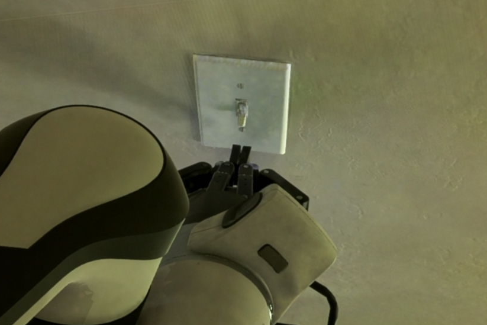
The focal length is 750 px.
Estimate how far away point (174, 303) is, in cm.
42.0
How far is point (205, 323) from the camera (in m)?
0.408
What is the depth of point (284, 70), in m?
0.603
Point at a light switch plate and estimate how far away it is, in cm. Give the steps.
Pixel: (248, 84)
Edge pixels: (196, 100), (287, 109)
Span in the image = sqrt((287 - 196)^2 + (109 - 100)^2) = 91 px
Physical span ≈ 7.9 cm
Distance from the camera = focal length * physical span / span in the image = 750 * 7.9 / 91 = 65.1 cm
